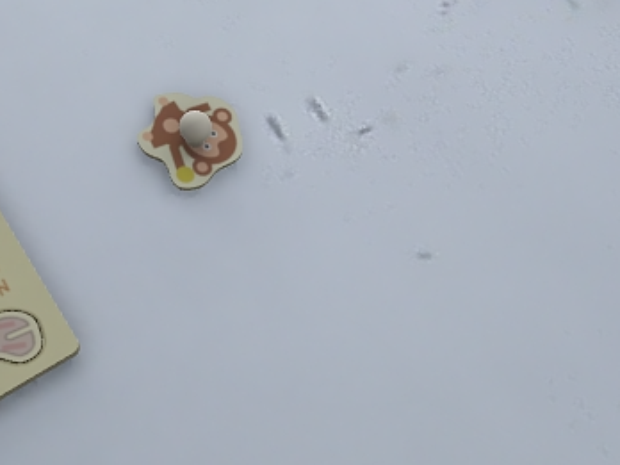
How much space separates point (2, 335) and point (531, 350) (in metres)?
0.19

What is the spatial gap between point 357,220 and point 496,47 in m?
0.11

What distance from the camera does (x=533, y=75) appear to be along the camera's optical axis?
306 millimetres

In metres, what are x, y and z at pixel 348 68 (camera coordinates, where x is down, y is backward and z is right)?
(-0.070, -0.292, 0.016)

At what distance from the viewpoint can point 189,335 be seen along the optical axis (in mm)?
233

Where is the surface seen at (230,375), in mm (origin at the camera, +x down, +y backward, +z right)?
(51, -230, -29)

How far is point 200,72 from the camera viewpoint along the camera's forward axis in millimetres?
279

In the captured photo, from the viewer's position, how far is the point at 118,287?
236mm

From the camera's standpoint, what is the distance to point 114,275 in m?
0.24

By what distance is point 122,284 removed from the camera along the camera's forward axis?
237 mm

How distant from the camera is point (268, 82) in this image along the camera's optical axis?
0.28 meters

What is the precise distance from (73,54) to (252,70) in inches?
2.92

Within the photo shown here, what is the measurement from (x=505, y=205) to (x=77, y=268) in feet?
0.56

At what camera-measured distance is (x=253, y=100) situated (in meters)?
0.28

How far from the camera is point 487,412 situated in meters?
0.24

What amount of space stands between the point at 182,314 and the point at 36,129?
96mm

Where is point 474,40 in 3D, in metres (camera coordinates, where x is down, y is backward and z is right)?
(-0.086, -0.309, 0.073)

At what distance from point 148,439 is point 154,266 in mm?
63
